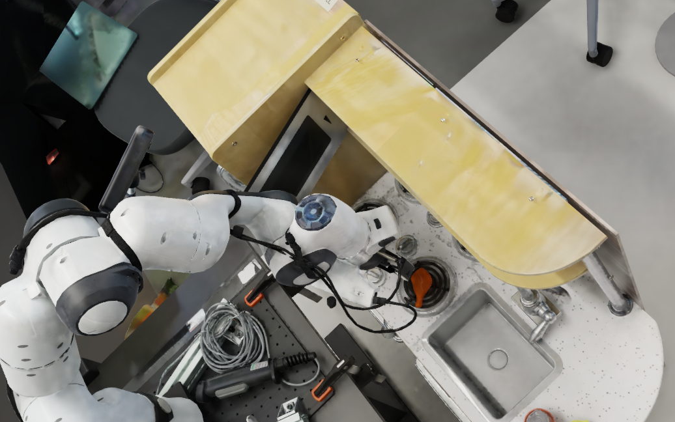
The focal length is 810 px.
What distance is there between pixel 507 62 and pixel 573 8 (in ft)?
0.843

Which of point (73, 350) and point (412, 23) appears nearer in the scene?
point (73, 350)

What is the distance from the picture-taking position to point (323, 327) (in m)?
2.434

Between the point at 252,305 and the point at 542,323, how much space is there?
23.26 inches

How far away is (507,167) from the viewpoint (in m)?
1.284

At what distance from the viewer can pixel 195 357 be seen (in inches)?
66.13

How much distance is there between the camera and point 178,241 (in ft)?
3.801

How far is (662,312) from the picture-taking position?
2.045 meters

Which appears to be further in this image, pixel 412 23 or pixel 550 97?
pixel 412 23

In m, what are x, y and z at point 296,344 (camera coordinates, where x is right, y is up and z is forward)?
(-0.082, -0.268, 1.636)

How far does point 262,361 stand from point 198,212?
21.70 inches

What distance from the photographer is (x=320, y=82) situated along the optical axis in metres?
1.510

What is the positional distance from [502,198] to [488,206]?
0.082 feet

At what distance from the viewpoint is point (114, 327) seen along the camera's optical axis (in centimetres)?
112.9

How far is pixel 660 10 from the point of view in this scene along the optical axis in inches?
92.62

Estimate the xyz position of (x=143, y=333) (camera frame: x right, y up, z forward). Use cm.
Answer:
(-43.4, -27.5, 182.2)

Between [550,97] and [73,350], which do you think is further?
[550,97]
